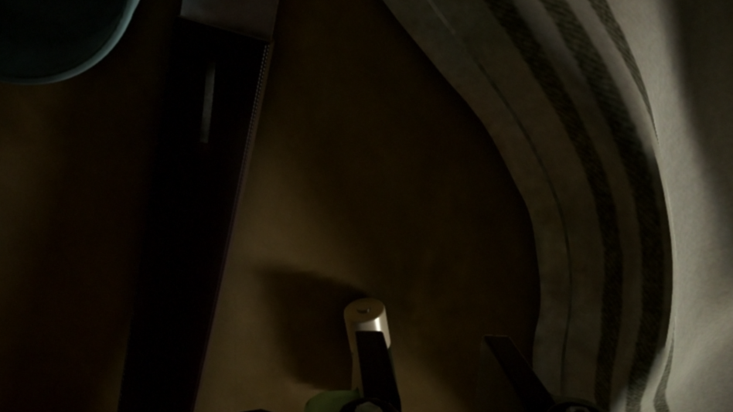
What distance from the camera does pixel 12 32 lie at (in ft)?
0.59

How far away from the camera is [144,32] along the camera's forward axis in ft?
0.63

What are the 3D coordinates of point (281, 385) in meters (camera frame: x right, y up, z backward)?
(-0.032, -0.069, -0.251)

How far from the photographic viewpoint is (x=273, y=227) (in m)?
0.22

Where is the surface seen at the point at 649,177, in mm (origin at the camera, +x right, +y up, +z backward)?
(66, 7, -154)

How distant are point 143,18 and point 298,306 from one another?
108 mm

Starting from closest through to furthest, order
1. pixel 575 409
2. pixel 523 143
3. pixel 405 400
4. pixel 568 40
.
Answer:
pixel 575 409
pixel 568 40
pixel 523 143
pixel 405 400

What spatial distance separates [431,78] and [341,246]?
0.212 ft

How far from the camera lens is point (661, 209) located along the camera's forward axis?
15.5cm

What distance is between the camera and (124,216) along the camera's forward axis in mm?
222

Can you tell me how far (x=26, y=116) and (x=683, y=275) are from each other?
0.20m

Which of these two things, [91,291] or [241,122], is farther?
[91,291]

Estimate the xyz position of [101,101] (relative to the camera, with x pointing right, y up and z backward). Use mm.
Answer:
(-83, 33, -204)

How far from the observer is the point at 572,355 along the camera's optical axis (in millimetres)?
200

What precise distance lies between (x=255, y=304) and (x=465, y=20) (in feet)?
0.42

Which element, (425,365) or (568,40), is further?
(425,365)

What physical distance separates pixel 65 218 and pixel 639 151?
0.18m

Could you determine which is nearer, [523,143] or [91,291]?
[523,143]

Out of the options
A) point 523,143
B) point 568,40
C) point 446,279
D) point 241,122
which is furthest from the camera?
point 446,279

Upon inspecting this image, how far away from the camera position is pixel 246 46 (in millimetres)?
182

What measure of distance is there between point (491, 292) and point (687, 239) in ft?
0.22

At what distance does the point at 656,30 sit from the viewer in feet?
0.53

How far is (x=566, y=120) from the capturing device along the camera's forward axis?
158 mm
